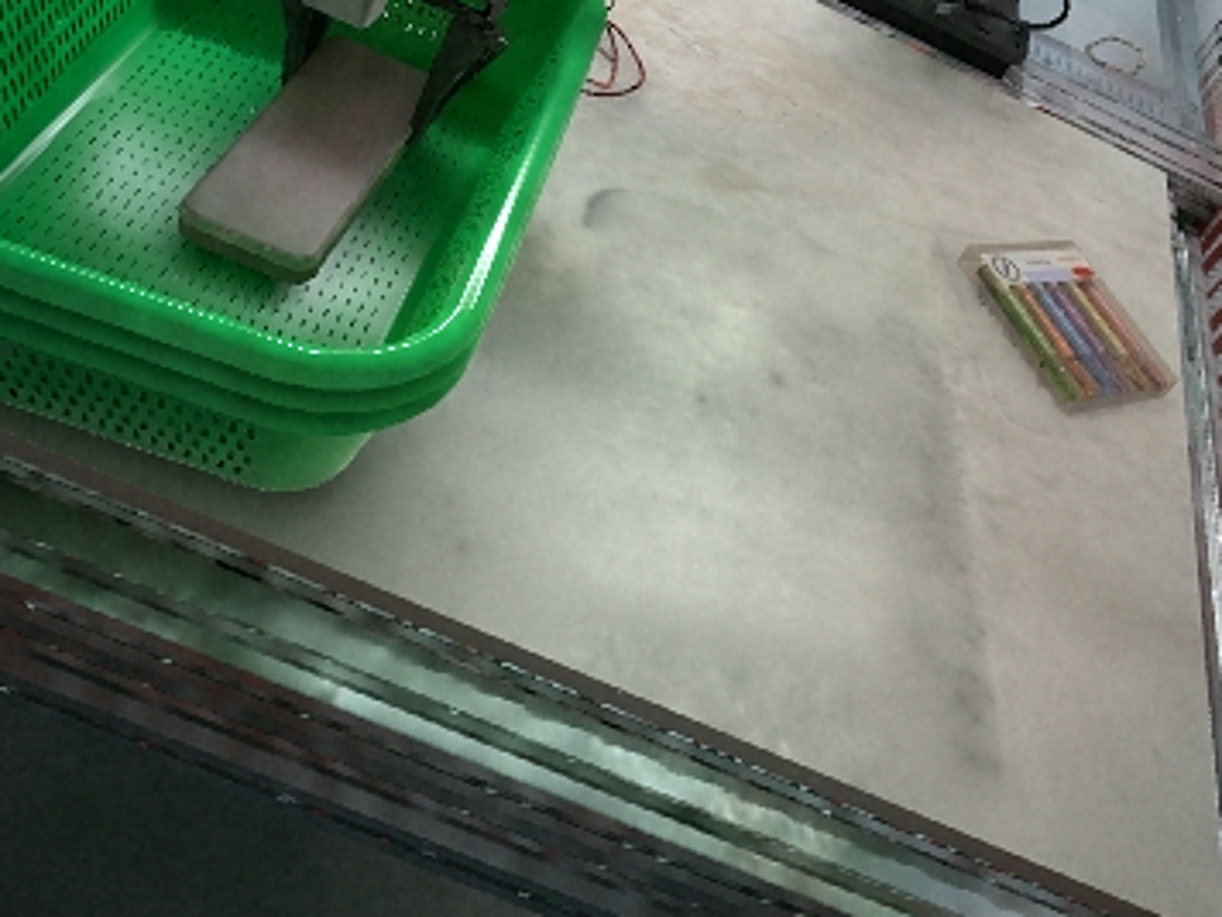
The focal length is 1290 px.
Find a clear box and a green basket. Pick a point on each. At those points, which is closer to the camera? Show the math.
Clear box: pixel (1079, 376), depth ≈ 84.0 cm
Green basket: pixel (290, 465), depth ≈ 54.5 cm
Comparison: 54.5 < 84.0
Answer: green basket
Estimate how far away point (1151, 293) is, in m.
0.982
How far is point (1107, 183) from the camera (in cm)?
107.5
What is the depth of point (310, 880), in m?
1.034
